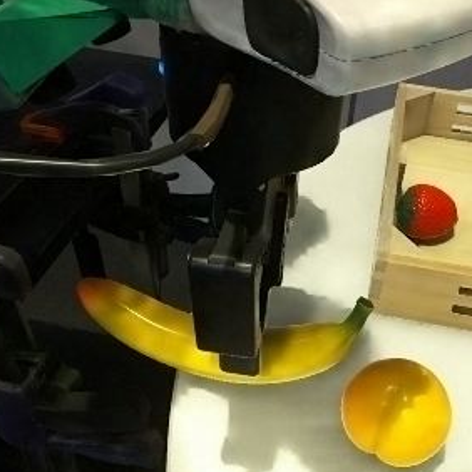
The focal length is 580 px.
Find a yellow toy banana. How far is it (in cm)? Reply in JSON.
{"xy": [332, 338], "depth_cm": 32.8}
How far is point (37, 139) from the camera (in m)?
0.470
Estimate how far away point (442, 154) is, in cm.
57.9
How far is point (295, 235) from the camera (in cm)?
48.0
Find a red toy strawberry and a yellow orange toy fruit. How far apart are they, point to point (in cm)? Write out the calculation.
Red toy strawberry: at (436, 220), depth ~ 45.7 cm
Yellow orange toy fruit: at (415, 425), depth ~ 30.1 cm
Gap in the image plane ~ 14.0 cm
Depth gap = 45.7 - 30.1 = 15.6 cm
Distance = sqrt(gap in the image plane**2 + depth gap**2) = sqrt(14.0**2 + 15.6**2) = 21.0 cm
